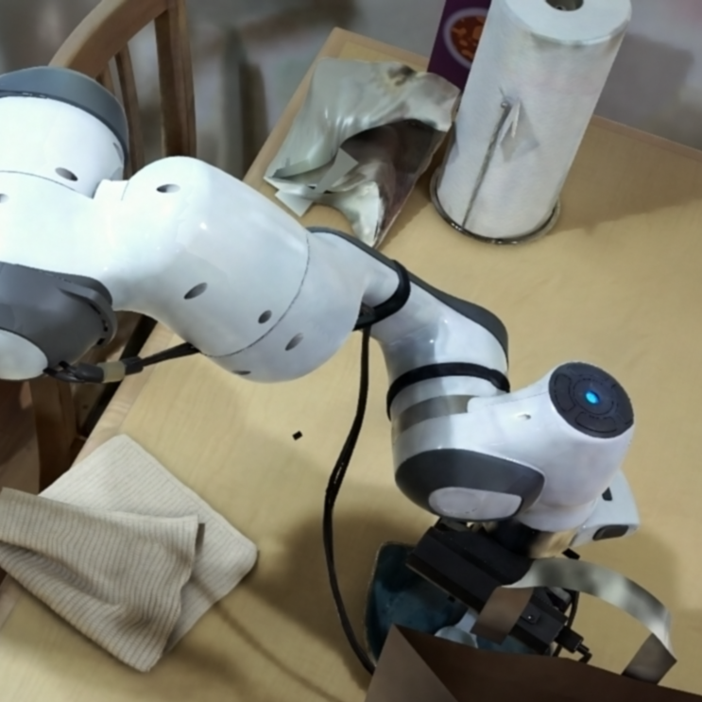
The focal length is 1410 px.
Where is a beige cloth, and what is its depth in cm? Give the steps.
Location: (92, 556)
Edges: (48, 487), (200, 617)
Size in the image = √((200 − 48)² + (617 − 487)²) = 200 px
Actual size ≈ 20.9 cm
Distance = focal length × actual size / size in the image = 1410 × 20.9 / 200 = 147.3 cm
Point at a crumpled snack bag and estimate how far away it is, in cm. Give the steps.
Location: (340, 106)
Edges: (331, 205), (398, 62)
Size in the image = √((398 − 331)² + (205 − 62)²) = 158 px
Actual size ≈ 18.1 cm
Distance = focal length × actual size / size in the image = 1410 × 18.1 / 158 = 161.5 cm
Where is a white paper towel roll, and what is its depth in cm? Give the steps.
Location: (537, 80)
Edges: (465, 90), (586, 127)
Size in the image = √((586 − 465)² + (127 − 90)²) = 127 px
Actual size ≈ 13.9 cm
Distance = focal length × actual size / size in the image = 1410 × 13.9 / 127 = 154.3 cm
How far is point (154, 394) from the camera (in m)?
1.515
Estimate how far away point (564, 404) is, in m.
1.049
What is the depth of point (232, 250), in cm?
88.5
